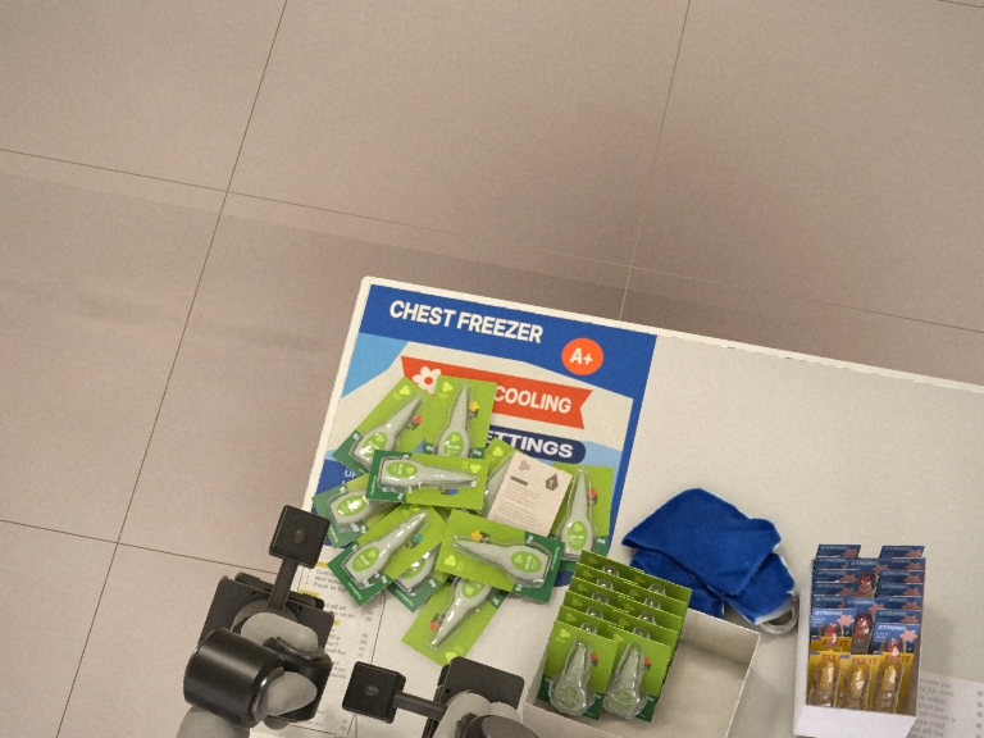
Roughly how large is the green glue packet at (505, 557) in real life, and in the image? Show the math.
True size ≈ 11.4 cm
Edge pixels: (443, 538), (557, 573)
Apparent size = √((557 − 443)² + (573 − 538)²) = 119 px
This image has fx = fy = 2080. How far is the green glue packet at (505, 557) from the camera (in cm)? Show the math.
Distance from the camera = focal length × true size ÷ apparent size = 2080 × 11.4 ÷ 119 = 199.3 cm
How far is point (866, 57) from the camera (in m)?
3.317
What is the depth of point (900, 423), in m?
2.083
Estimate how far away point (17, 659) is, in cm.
284.7
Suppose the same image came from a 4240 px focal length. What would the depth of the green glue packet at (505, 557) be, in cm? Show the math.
Distance from the camera = focal length × true size ÷ apparent size = 4240 × 11.4 ÷ 119 = 406.2 cm
